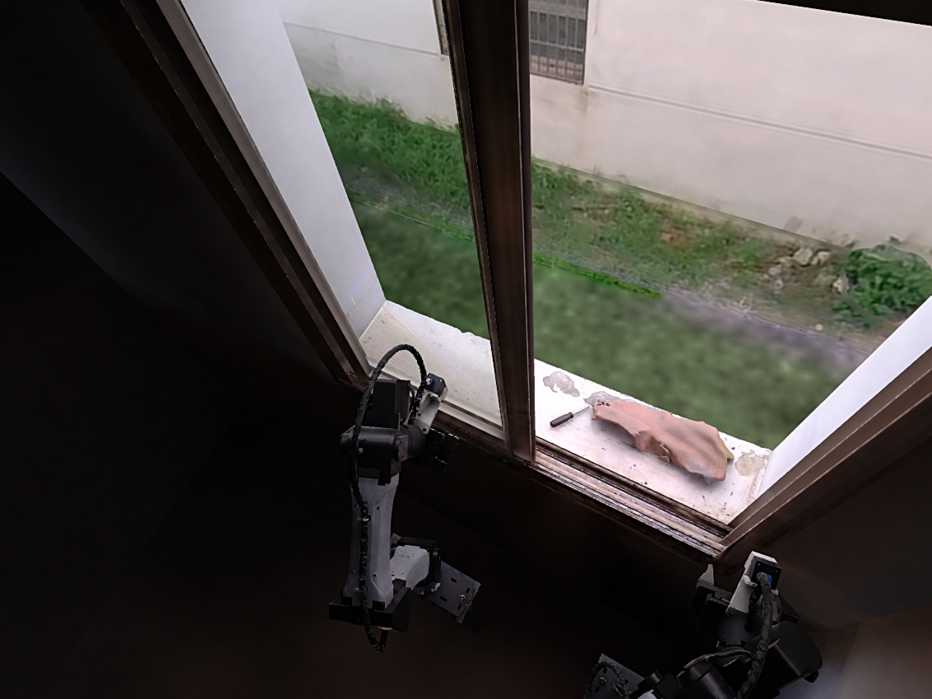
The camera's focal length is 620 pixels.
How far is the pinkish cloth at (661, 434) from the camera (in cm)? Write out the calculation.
Physical size ≈ 9.6 cm
Edge pixels: (652, 453), (672, 413)
Size in the image = √((672 - 652)² + (453 - 413)²) = 45 px
Depth = focal length · physical size / size in the image = 620 · 9.6 / 45 = 132.3 cm
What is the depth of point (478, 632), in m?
2.134
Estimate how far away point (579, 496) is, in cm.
127.4
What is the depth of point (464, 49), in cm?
47.9
